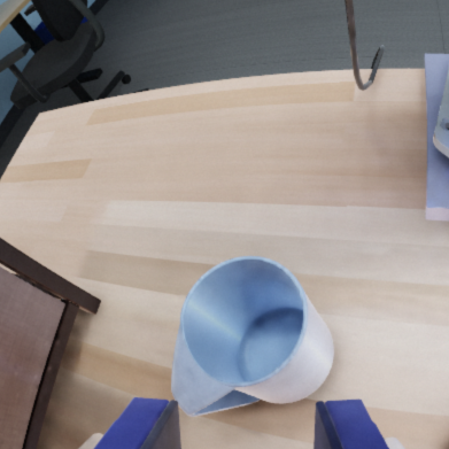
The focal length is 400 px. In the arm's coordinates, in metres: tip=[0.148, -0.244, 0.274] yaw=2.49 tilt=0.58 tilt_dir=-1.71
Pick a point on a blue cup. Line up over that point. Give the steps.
Blue cup: pixel (217, 358)
Where the gripper would land: (342, 436)
Offset right in the picture ≈ -0.077 m
Offset up in the picture ≈ 0.055 m
Picture right, in the arm's axes = (cos(yaw), sin(yaw)) = (cos(2.49), sin(2.49)) = (-0.795, 0.606)
Picture up, in the arm's axes = (-sin(yaw), cos(yaw)) = (-0.606, -0.795)
Move = offset right · picture right + offset up · picture up = -0.077 · (-0.795, 0.606) + 0.055 · (-0.606, -0.795) = (0.028, -0.090) m
Goal = tip + move = (0.148, -0.244) + (0.028, -0.090) = (0.176, -0.334) m
Length of the move = √(0.028² + (-0.090)²) = 0.094 m
Lined up already (within 0.02 m)? 0.094 ≥ 0.02, so no
